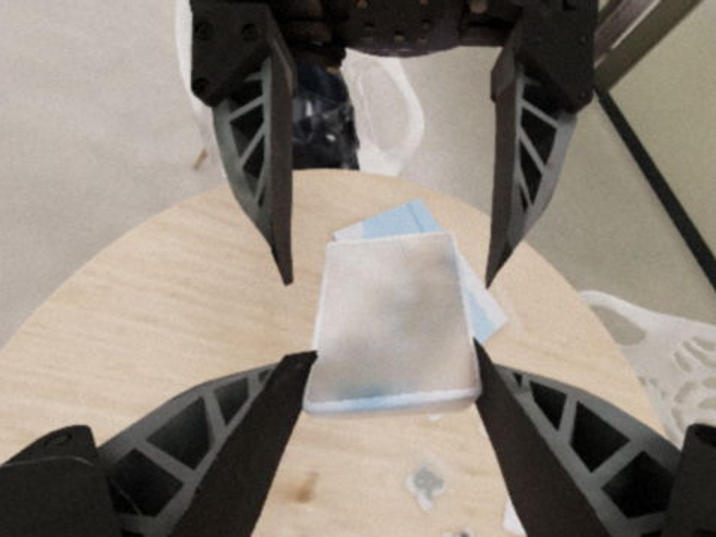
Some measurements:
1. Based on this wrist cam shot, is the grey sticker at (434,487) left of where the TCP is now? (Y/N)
N
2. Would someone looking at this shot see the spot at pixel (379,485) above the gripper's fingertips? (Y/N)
N.
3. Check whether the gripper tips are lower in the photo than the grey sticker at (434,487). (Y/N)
N.
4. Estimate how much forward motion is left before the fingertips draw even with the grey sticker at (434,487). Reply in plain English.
The grey sticker at (434,487) is 24.1 centimeters ahead.
